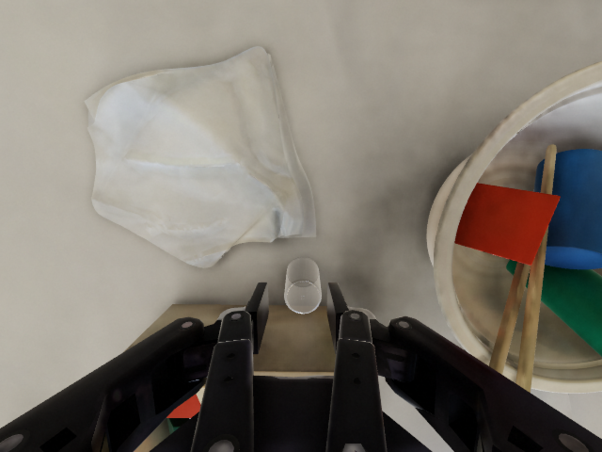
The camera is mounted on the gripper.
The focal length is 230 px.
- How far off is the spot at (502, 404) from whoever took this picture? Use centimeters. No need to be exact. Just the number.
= 6
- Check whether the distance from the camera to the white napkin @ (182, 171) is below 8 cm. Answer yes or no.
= no
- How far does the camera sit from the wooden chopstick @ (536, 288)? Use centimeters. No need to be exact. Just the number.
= 12
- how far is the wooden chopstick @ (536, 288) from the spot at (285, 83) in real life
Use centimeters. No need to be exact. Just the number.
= 18
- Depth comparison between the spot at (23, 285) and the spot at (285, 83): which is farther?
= spot at (23, 285)
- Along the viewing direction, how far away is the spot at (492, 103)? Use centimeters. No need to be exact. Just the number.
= 15
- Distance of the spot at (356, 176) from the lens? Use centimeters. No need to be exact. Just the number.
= 16
